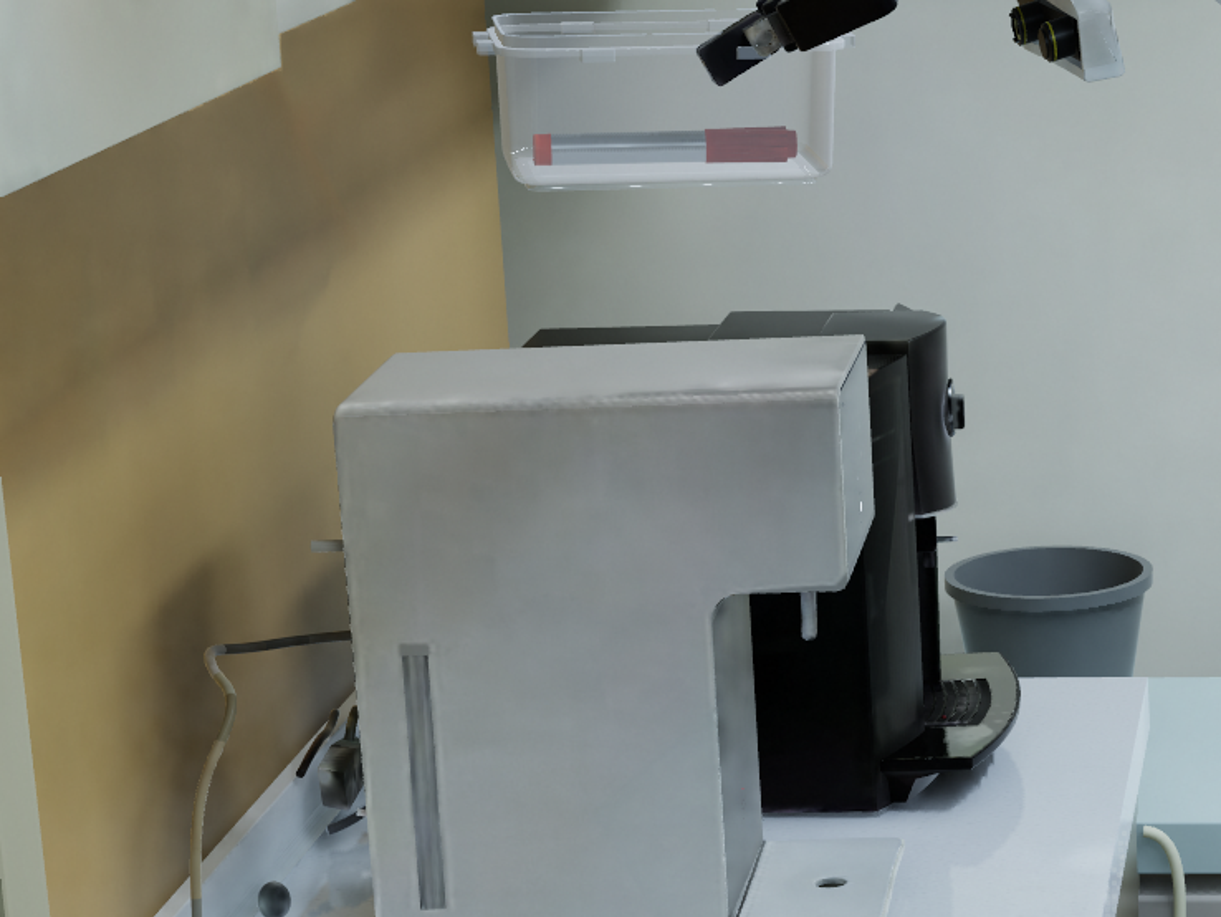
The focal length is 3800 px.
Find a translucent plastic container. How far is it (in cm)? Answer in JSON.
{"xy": [637, 73], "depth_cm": 191.3}
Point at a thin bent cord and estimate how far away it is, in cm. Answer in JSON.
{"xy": [227, 724], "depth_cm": 248.3}
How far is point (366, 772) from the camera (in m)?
2.530
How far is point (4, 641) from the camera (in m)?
0.552
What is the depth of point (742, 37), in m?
1.905
